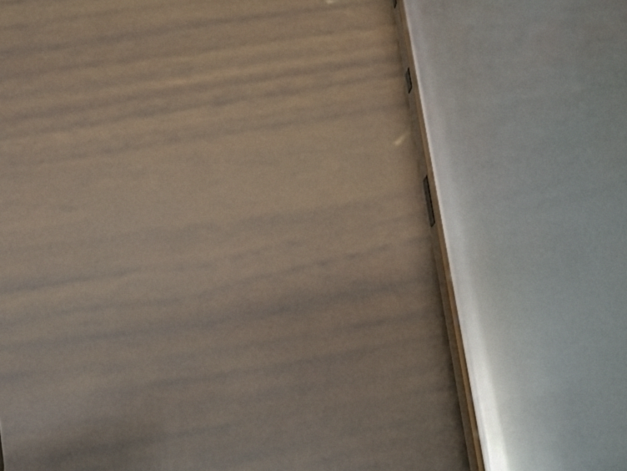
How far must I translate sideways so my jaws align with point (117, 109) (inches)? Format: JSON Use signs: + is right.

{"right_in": -2.1}

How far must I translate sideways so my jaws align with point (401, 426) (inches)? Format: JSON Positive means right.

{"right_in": 0.5}

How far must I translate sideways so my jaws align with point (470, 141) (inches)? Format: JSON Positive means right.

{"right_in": 1.1}

